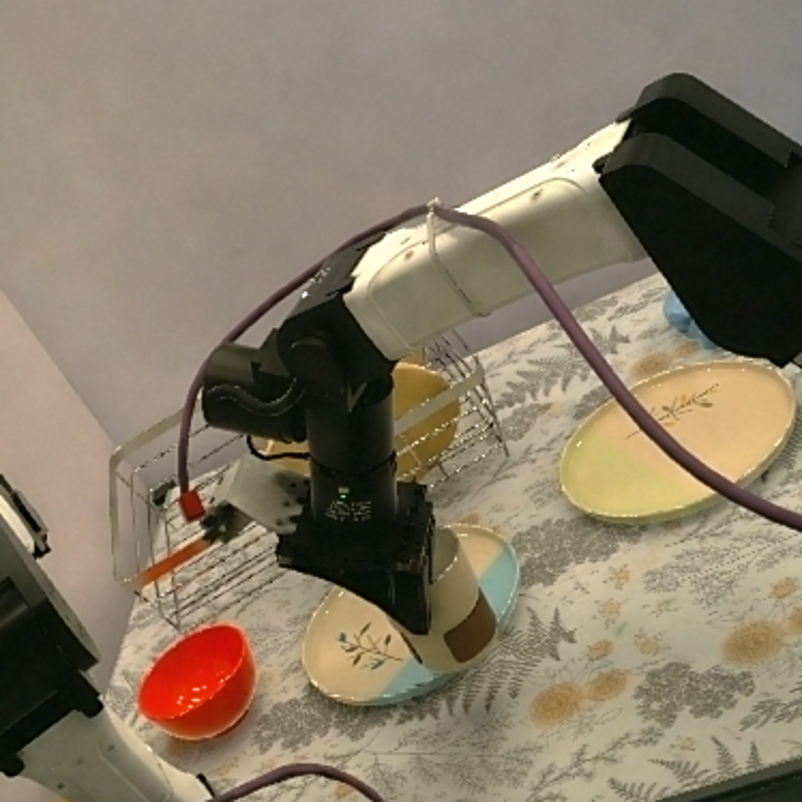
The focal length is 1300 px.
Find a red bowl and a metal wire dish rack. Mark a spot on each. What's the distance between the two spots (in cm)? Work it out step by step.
Red bowl: at (198, 676), depth ≈ 119.3 cm
Metal wire dish rack: at (174, 560), depth ≈ 121.2 cm
Gap in the image plane ≈ 10.7 cm
Depth gap = 121.2 - 119.3 = 1.9 cm
Total distance = √(gap in the image plane² + depth gap²) = √(10.7² + 1.9²) = 10.9 cm
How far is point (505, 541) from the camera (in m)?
1.127
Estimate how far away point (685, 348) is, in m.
1.251
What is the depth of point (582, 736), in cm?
91.7
